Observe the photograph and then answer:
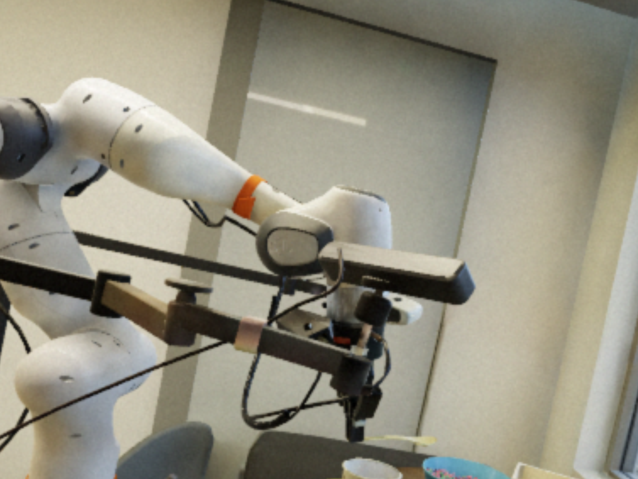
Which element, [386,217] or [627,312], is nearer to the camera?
[386,217]

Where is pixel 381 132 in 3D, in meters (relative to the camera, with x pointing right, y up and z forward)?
(0.275, 0.438, 2.542)

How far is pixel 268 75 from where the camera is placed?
101.27 inches

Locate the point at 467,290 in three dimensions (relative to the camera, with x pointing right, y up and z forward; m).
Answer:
(0.133, -0.045, 0.513)

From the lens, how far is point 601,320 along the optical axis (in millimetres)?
2167

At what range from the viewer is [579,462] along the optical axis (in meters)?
2.117

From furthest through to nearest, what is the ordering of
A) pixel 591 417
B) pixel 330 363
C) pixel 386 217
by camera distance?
pixel 591 417, pixel 386 217, pixel 330 363

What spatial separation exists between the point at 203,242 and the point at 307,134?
60.5 centimetres

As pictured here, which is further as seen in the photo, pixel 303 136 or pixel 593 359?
pixel 303 136

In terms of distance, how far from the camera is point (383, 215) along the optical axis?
31.21 inches

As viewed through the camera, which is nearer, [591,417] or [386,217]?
[386,217]

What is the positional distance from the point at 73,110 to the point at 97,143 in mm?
51

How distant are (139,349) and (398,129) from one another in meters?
1.787

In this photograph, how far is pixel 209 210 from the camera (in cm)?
255.9

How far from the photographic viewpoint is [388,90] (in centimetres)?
254.7

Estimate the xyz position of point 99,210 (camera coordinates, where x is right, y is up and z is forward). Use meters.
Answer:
(-0.827, 0.095, 2.594)

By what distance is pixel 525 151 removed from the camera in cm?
252.0

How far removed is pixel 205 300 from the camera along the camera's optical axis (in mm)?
2547

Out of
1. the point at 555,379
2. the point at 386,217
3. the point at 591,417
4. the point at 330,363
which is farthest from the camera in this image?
the point at 555,379

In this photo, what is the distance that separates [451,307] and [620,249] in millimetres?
747

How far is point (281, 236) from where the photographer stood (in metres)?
0.803

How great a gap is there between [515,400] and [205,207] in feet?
5.065

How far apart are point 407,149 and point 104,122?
1.800 m
